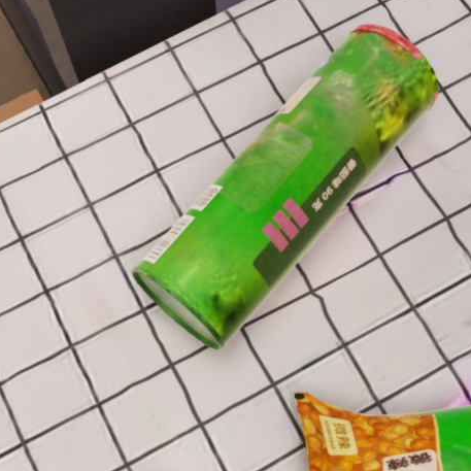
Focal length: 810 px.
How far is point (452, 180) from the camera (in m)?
0.508
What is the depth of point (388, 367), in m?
0.469
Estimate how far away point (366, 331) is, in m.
0.479
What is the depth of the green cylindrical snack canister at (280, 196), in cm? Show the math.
Actual span ≈ 20.9 cm
Endpoints: (170, 317), (417, 48)
Span in pixels = sqrt((417 - 170)^2 + (317 - 48)^2) = 365 px
Distance = focal length * actual span / span in pixels = 810 * 20.9 / 365 = 46.4 cm
